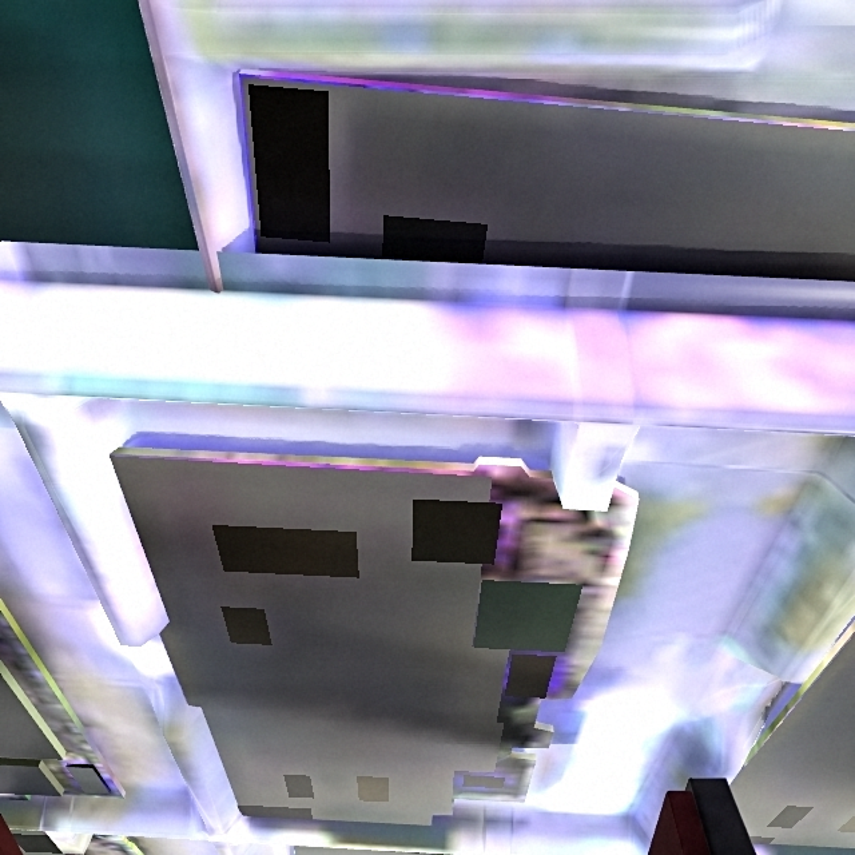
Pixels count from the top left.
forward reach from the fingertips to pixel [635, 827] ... 0.3 inches
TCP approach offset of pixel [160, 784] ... 0.5 inches
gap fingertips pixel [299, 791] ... 1.0 inches
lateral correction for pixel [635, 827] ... Right
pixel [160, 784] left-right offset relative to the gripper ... 1.4 inches to the left
